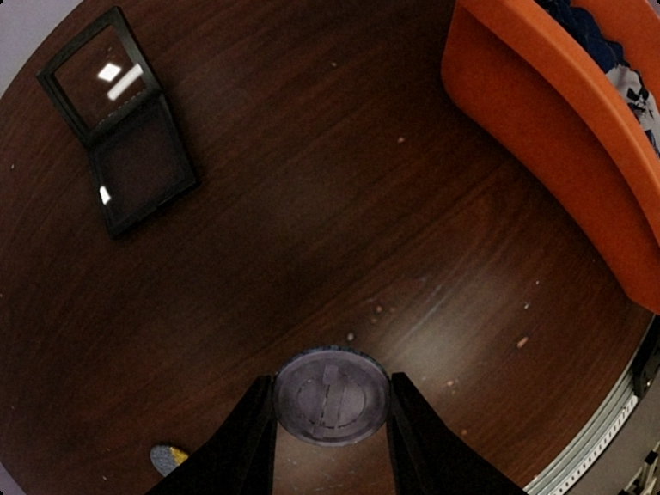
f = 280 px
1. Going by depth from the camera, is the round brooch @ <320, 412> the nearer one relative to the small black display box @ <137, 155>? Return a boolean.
true
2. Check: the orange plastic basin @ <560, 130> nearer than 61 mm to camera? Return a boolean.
false
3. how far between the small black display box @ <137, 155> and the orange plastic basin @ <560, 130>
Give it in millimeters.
It's about 226 mm.
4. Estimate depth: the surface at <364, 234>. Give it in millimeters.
Estimated at 151 mm.
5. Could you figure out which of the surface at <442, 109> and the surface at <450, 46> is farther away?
The surface at <442, 109> is the farther one.
